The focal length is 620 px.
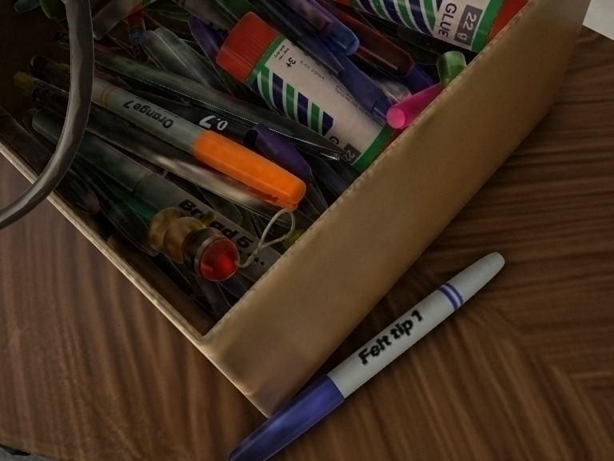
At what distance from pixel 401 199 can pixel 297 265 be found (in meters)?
0.053

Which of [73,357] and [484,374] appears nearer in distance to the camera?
[484,374]

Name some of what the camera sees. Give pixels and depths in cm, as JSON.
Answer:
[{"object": "cardboard box", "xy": [330, 282], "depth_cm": 20.0}, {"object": "marker", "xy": [320, 404], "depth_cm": 23.7}]

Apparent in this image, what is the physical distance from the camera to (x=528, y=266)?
265 millimetres

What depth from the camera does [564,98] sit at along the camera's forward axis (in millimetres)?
304

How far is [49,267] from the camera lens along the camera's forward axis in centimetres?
29.6

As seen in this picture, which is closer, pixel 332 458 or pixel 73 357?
pixel 332 458

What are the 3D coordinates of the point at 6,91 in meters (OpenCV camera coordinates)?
(-0.162, -0.075, 0.335)

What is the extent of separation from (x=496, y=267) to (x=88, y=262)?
18.7 centimetres

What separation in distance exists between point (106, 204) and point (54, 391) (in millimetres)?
89

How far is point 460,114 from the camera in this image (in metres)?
0.199

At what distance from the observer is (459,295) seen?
25.1cm

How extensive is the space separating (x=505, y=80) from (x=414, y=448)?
0.140m

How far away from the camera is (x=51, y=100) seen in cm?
25.6

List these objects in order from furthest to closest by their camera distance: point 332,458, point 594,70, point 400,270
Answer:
point 594,70
point 400,270
point 332,458

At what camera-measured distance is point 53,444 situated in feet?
0.835

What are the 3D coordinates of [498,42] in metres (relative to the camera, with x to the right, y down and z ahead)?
(0.058, -0.057, 0.188)

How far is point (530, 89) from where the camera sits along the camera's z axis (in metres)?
0.249
